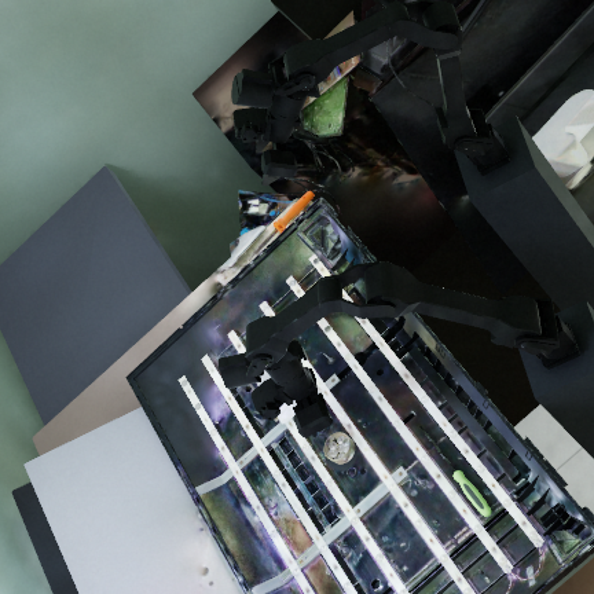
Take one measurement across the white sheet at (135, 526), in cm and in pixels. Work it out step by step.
Actual size ≈ 26.3 cm
Edge pixels: (66, 561), (192, 499)
Size in the image = √((192 − 66)² + (561 − 499)²) = 140 px
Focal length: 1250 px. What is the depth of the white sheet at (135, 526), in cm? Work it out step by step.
Depth = focal length × actual size / size in the image = 1250 × 26.3 / 140 = 234.8 cm
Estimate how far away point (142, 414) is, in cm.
258.1
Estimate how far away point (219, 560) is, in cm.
230.1
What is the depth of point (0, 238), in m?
3.382
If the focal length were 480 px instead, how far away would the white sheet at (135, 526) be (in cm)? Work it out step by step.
Depth = focal length × actual size / size in the image = 480 × 26.3 / 140 = 90.2 cm
